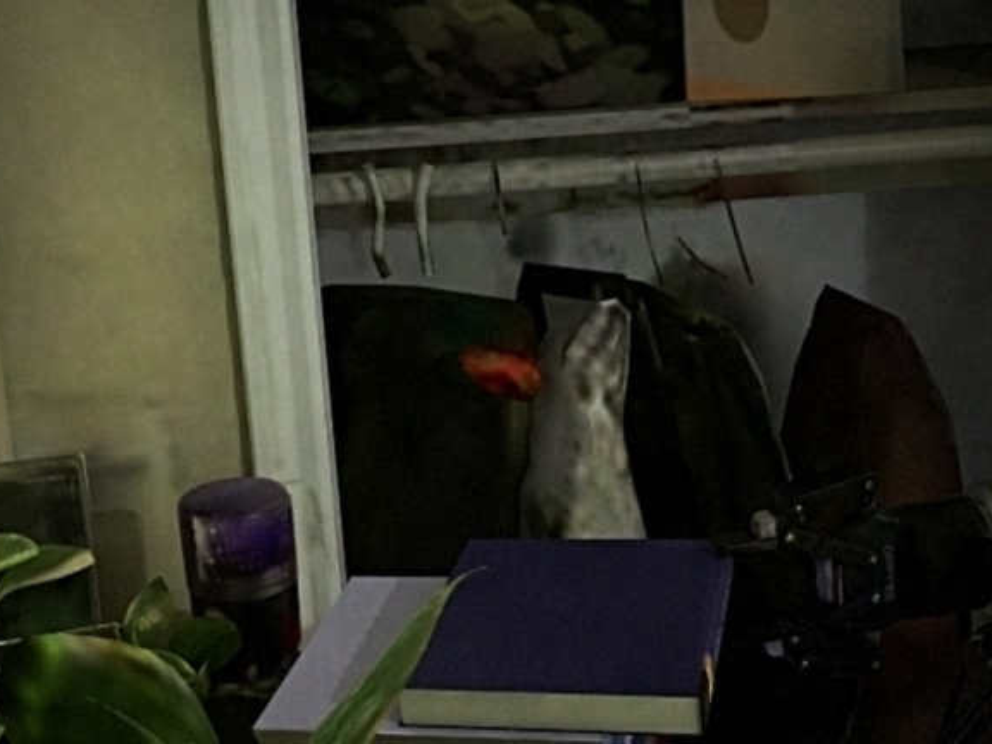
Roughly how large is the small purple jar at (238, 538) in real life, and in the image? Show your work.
Real span ~ 8.3 cm
Opposite edges: (180, 544), (294, 534)
Span in pixels = sqrt((294 - 180)**2 + (544 - 534)**2) = 114 px
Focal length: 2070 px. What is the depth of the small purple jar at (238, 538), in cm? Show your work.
Depth = focal length * real span / span in pixels = 2070 * 8.3 / 114 = 150.7 cm
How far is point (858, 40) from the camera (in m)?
2.072
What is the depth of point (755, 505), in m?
1.971
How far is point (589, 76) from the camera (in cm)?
206.9
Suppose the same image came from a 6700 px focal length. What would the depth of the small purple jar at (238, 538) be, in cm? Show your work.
Depth = focal length * real span / span in pixels = 6700 * 8.3 / 114 = 487.8 cm
